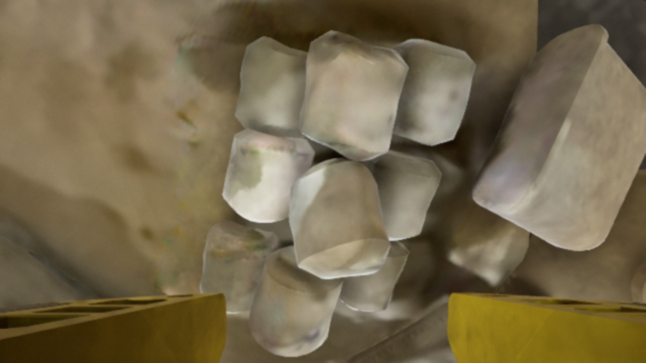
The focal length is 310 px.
For the fingertips to meet the clay pellet at <344, 217>, what sideways, vertical and forward/back shift is required?
0.4 cm right / 2.0 cm up / 3.6 cm forward
What forward advance puts the fingertips level with the beige block at <597, 127>?
5.2 cm
Which way must you shift to be aligned with the beige block at <597, 127>: left or right?
Right
Relative to the gripper, is the spot at <299, 62> on the left?
Yep
Check: the spot at <7, 280> lies to the left of the end effector?
Yep
left or right of the jaws: the spot at <375, 224>
Right
